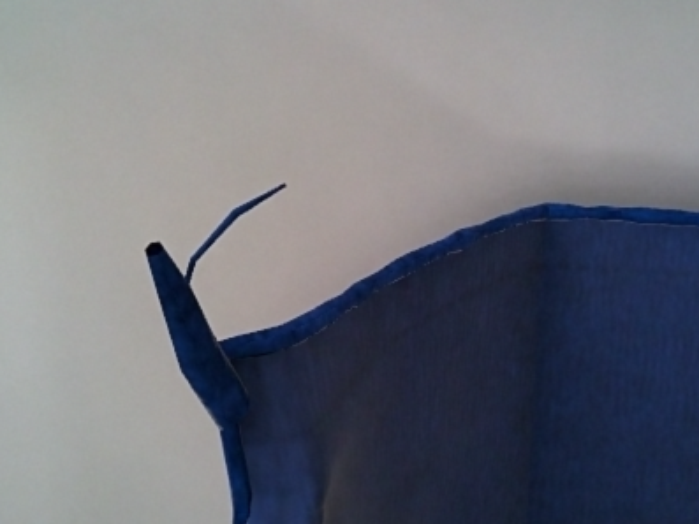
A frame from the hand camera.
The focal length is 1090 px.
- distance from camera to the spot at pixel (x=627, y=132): 18 centimetres
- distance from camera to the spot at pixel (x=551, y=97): 18 centimetres
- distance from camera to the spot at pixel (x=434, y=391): 15 centimetres
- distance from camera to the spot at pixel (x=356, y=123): 18 centimetres
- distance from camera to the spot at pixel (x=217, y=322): 20 centimetres
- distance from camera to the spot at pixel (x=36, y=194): 20 centimetres
